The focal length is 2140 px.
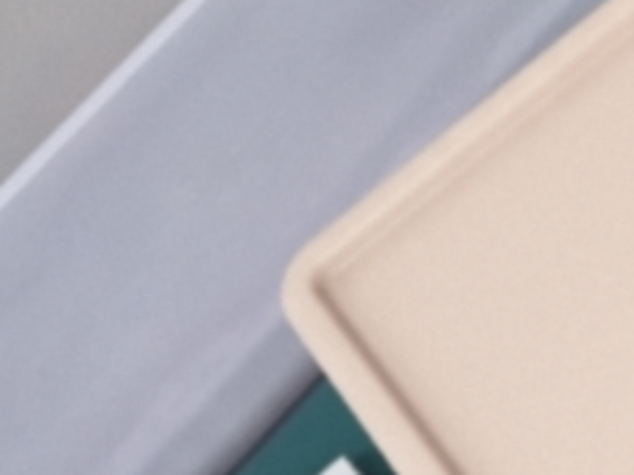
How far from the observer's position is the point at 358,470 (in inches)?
25.69

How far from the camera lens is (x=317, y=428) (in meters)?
0.668

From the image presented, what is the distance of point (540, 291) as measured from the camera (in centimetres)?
47.2

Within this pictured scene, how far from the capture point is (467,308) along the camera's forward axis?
0.479 meters

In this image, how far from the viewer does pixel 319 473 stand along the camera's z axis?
0.659 meters

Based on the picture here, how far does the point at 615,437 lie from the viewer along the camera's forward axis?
1.456 feet

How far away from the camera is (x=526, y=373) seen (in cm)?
46.3

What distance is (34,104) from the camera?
0.577m
